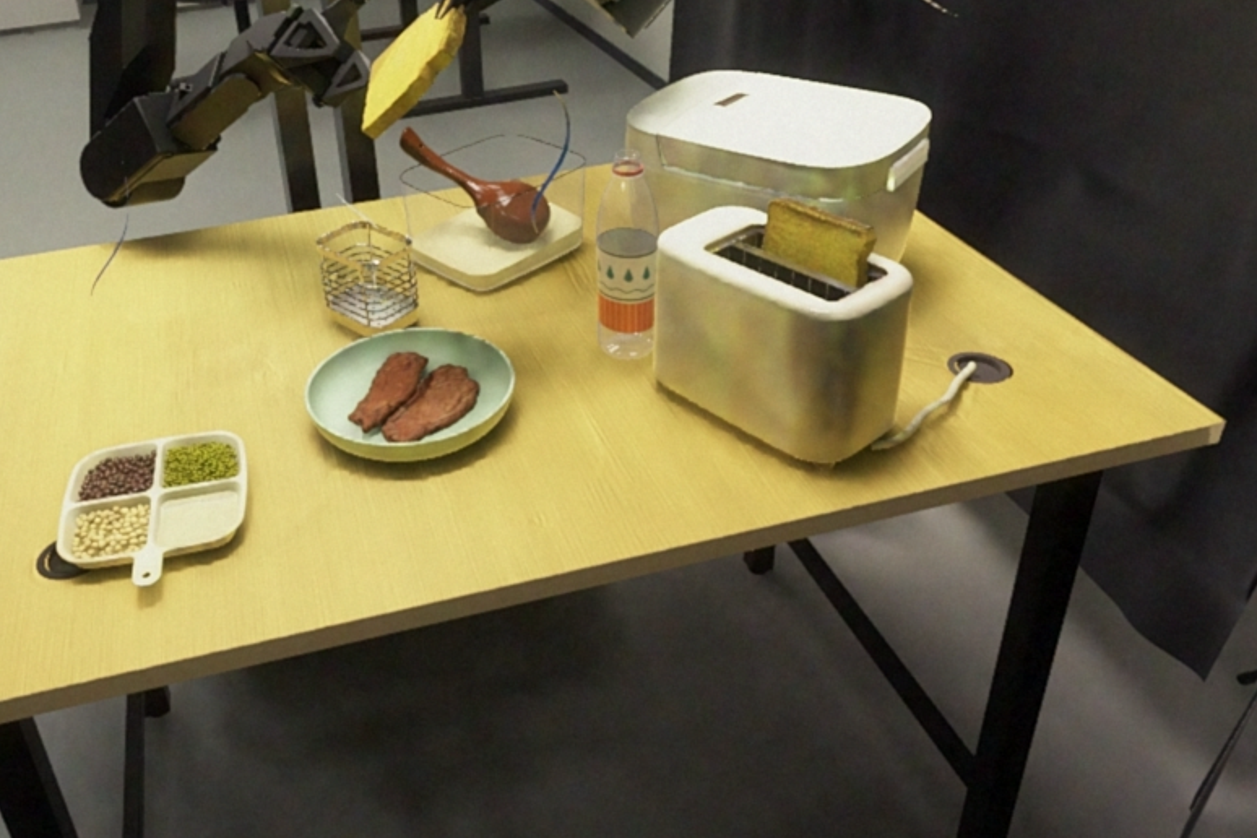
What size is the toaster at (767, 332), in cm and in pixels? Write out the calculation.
Physical size ≈ 23.4 cm
Opposite edges: (656, 291), (901, 381)
Size in pixels = √((901 - 656)² + (381 - 291)²) = 261 px
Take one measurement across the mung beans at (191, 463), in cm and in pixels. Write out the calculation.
Physical size ≈ 6.7 cm
Opposite edges: (164, 468), (236, 456)
Size in pixels = √((236 - 164)² + (468 - 456)²) = 73 px
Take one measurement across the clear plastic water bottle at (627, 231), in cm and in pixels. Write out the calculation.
Physical size ≈ 21.9 cm
Opposite edges: (627, 149), (627, 358)
Size in pixels = 358 - 149 = 209 px
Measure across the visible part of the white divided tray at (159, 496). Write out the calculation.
Physical size ≈ 15.9 cm
Opposite edges: (60, 525), (244, 499)
Size in pixels = √((244 - 60)² + (525 - 499)²) = 186 px
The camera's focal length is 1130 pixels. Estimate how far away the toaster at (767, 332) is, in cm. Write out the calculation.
Distance = focal length · physical size / size in pixels = 1130 · 23.4 / 261 = 101.3 cm
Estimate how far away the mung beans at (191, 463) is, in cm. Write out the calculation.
Distance = focal length · physical size / size in pixels = 1130 · 6.7 / 73 = 103.7 cm
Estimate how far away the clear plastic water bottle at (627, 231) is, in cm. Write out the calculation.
Distance = focal length · physical size / size in pixels = 1130 · 21.9 / 209 = 118.4 cm
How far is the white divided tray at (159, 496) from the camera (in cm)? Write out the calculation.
Distance = focal length · physical size / size in pixels = 1130 · 15.9 / 186 = 96.6 cm
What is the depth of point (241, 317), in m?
1.325
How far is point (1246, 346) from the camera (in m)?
1.307
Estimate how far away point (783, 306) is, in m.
0.962
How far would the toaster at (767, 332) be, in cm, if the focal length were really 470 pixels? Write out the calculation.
Distance = focal length · physical size / size in pixels = 470 · 23.4 / 261 = 42.1 cm
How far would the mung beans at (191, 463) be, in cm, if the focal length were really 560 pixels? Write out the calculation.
Distance = focal length · physical size / size in pixels = 560 · 6.7 / 73 = 51.4 cm
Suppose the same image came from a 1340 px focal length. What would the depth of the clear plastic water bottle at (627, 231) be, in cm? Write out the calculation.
Distance = focal length · physical size / size in pixels = 1340 · 21.9 / 209 = 140.4 cm
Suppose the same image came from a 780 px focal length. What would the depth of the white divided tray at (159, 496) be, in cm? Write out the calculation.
Distance = focal length · physical size / size in pixels = 780 · 15.9 / 186 = 66.7 cm
